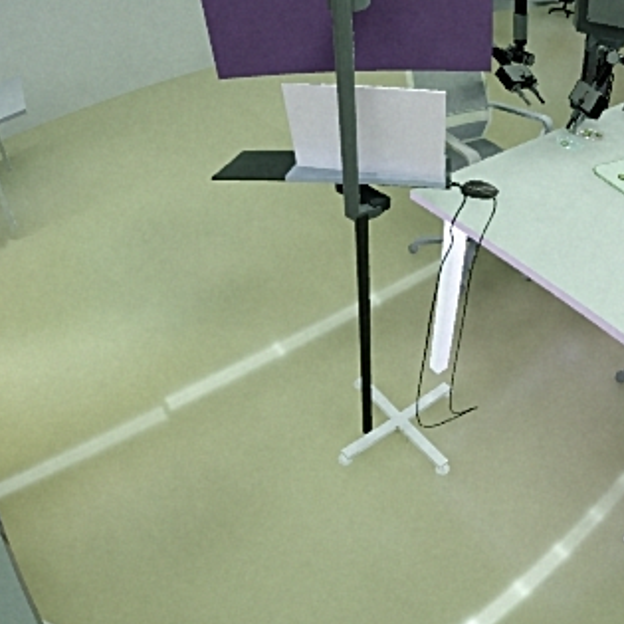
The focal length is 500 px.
* **which farther the point at (468, 260) vs the point at (375, 171):** the point at (468, 260)
* **the point at (486, 143) depth from viewpoint:** 208 cm
* **the point at (321, 153) vs the point at (482, 98) farther:** the point at (482, 98)
* **the point at (397, 163) distance to camera:** 101 cm
* **the point at (395, 167) camera distance:** 102 cm
